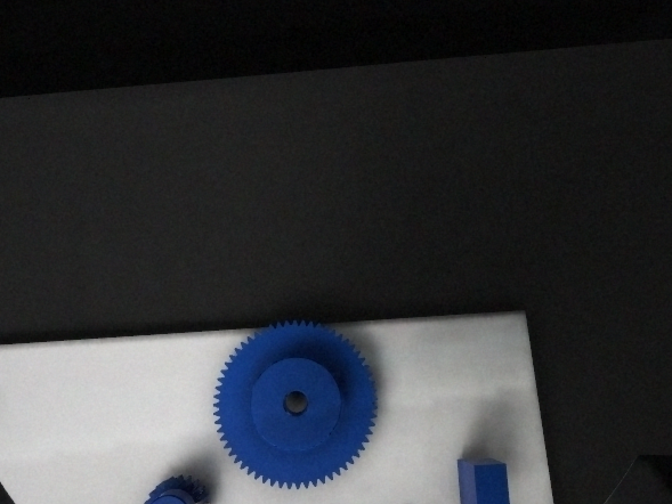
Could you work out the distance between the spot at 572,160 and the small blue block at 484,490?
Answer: 15.6cm or so.
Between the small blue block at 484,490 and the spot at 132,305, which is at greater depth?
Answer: the spot at 132,305
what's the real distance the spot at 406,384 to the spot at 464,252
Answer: Just about 6.5cm.
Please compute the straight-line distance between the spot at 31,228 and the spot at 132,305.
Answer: It's about 5.6cm.
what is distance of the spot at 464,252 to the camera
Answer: 23.3cm.
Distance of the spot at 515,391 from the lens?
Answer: The spot at 515,391 sits about 21.3cm away.
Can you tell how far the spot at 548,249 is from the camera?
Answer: It's roughly 23.6cm from the lens.
